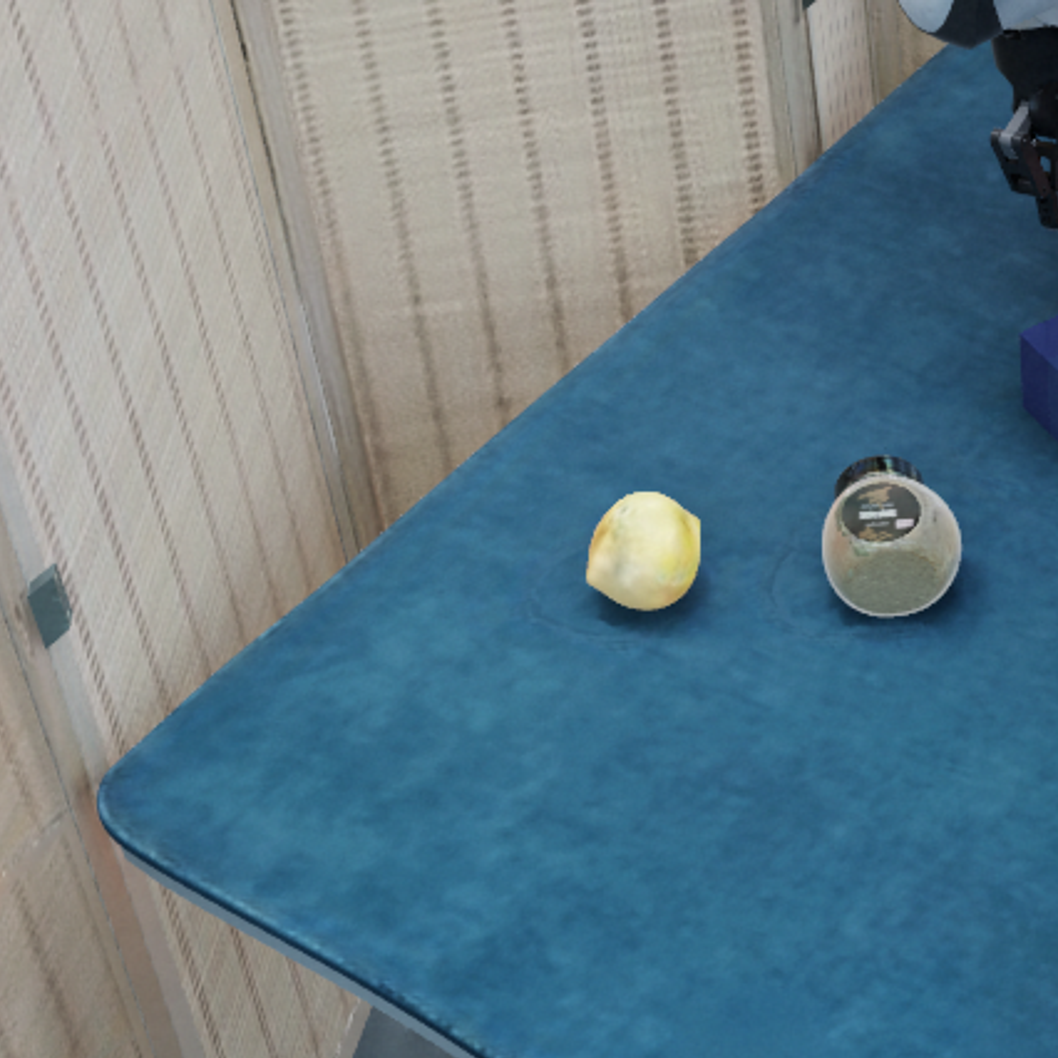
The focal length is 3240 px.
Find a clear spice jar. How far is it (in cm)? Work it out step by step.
Position in the image: (892, 532)
Edges: (891, 474), (891, 615)
Size in pixels = 615 − 474 = 141 px
Real size ≈ 9.2 cm
Distance from the camera = focal length × real size / size in pixels = 3240 × 9.2 / 141 = 211.4 cm
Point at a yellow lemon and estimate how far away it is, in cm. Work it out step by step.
Position in the image: (644, 525)
Edges: (620, 603), (672, 499)
Size in pixels = √((672 − 620)² + (603 − 499)²) = 116 px
Real size ≈ 7.7 cm
Distance from the camera = focal length × real size / size in pixels = 3240 × 7.7 / 116 = 215.1 cm
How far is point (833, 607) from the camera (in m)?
2.147
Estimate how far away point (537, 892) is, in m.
1.998
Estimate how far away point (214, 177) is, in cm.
235.8
